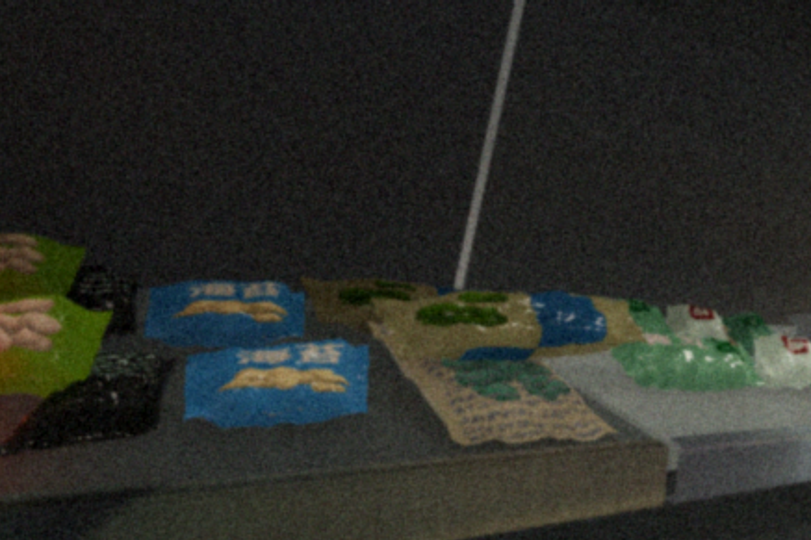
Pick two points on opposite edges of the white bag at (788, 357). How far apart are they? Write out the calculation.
True size ≈ 5.3 cm
Edges: (787, 338), (790, 387)
Apparent size = √((790 − 787)² + (387 − 338)²) = 49 px
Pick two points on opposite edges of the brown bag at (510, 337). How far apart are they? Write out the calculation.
True size ≈ 5.2 cm
Edges: (510, 293), (510, 361)
Apparent size = 361 − 293 = 68 px
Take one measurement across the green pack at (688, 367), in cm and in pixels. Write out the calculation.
True size ≈ 5.6 cm
Edges: (688, 334), (688, 391)
Apparent size = 391 − 334 = 57 px
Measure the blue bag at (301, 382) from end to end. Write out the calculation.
True size ≈ 11.3 cm
Edges: (183, 392), (367, 378)
Apparent size = √((367 − 183)² + (392 − 378)²) = 185 px
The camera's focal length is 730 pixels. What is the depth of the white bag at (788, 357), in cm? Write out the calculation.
Distance = focal length × true size / apparent size = 730 × 5.3 / 49 = 79.0 cm
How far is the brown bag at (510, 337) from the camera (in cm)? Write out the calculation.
Distance = focal length × true size / apparent size = 730 × 5.2 / 68 = 55.8 cm
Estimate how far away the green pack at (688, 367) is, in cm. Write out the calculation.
Distance = focal length × true size / apparent size = 730 × 5.6 / 57 = 71.7 cm
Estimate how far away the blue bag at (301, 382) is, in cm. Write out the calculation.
Distance = focal length × true size / apparent size = 730 × 11.3 / 185 = 44.6 cm
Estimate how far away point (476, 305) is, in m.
0.534
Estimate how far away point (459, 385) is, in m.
0.516
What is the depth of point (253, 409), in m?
0.419
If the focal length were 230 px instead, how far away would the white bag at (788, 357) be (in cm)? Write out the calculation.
Distance = focal length × true size / apparent size = 230 × 5.3 / 49 = 24.9 cm
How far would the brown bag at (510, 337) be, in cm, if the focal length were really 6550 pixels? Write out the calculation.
Distance = focal length × true size / apparent size = 6550 × 5.2 / 68 = 500.9 cm
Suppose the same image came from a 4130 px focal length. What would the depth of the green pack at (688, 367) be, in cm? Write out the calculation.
Distance = focal length × true size / apparent size = 4130 × 5.6 / 57 = 405.8 cm
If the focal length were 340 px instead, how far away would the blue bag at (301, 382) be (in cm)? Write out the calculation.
Distance = focal length × true size / apparent size = 340 × 11.3 / 185 = 20.8 cm
